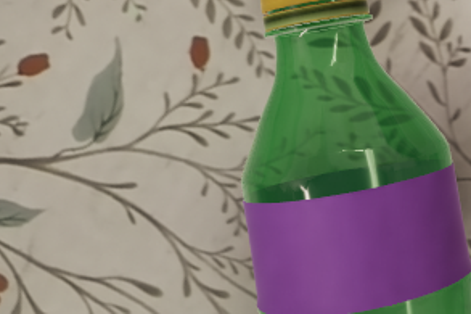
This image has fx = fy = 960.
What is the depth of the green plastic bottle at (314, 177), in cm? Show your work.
True size ≈ 5.8 cm
Opposite edges: (241, 188), (451, 158)
Size in the image = √((451 - 241)² + (188 - 158)²) = 212 px
Distance from the camera = focal length × true size / size in the image = 960 × 5.8 / 212 = 26.3 cm
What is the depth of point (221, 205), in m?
0.300
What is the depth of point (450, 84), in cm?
30.8
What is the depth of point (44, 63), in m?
0.295
